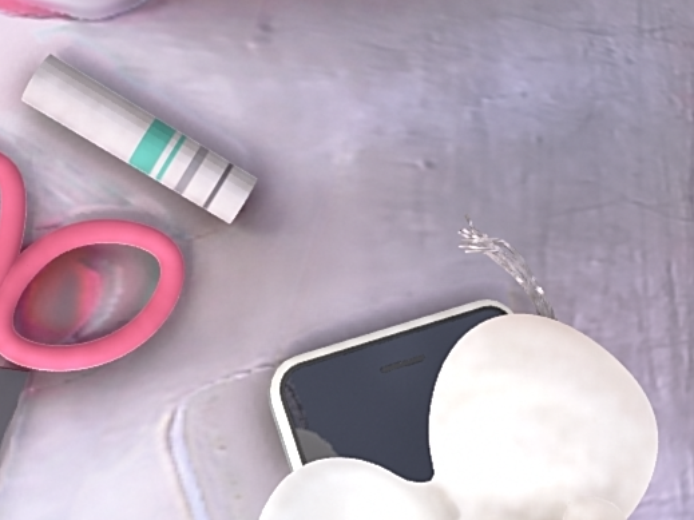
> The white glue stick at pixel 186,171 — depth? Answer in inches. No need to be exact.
14 inches.
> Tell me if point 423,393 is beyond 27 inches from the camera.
No.
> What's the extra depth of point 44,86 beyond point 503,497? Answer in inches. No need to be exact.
5 inches.
